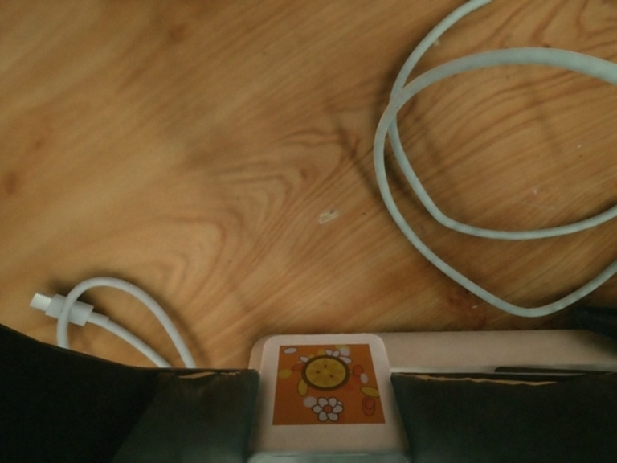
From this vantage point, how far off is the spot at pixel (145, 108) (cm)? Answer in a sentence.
The distance from the camera to the spot at pixel (145, 108) is 15.0 centimeters.
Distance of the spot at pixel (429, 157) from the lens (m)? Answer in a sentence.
The camera sees the spot at pixel (429, 157) at a depth of 0.158 meters.
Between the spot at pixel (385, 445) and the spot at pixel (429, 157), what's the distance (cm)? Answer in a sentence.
The actual distance between the spot at pixel (385, 445) and the spot at pixel (429, 157) is close to 12.1 centimeters.
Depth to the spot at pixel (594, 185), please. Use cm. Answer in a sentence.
The spot at pixel (594, 185) appears at a camera distance of 16.3 centimeters.
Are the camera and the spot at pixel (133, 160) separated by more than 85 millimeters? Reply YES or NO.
YES
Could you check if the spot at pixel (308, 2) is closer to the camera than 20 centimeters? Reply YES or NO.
YES
